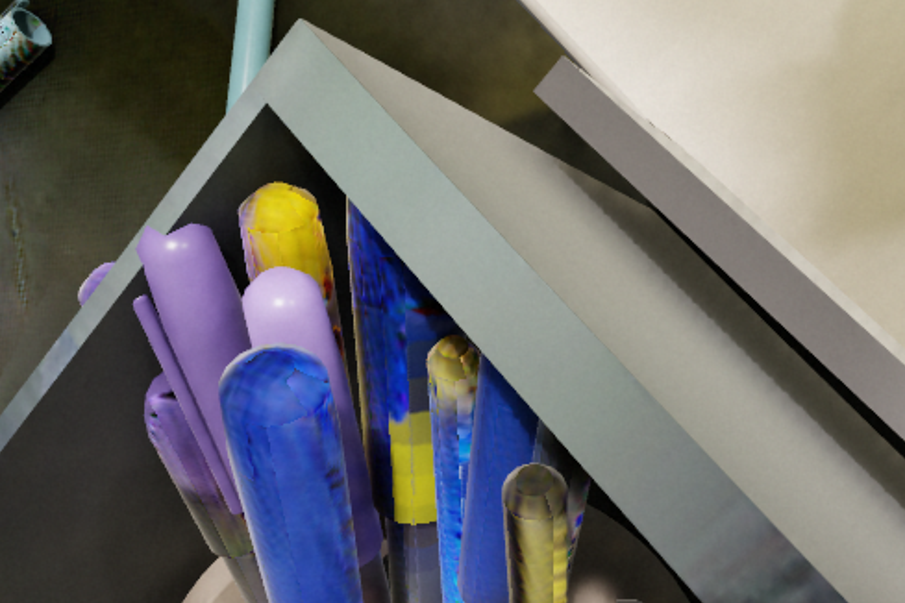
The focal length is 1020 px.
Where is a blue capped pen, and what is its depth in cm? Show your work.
Pixel: (313, 583)
Opposite edges: (263, 579), (359, 563)
Size in the image = √((359 − 263)² + (579 − 563)²) = 97 px
Real size ≈ 1.0 cm
Depth = focal length × real size / size in the image = 1020 × 1.0 / 97 = 10.5 cm
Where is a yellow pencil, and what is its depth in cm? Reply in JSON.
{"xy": [541, 542], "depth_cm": 9.3}
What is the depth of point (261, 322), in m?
0.098
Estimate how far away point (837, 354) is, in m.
0.115
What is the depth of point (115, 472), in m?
0.129
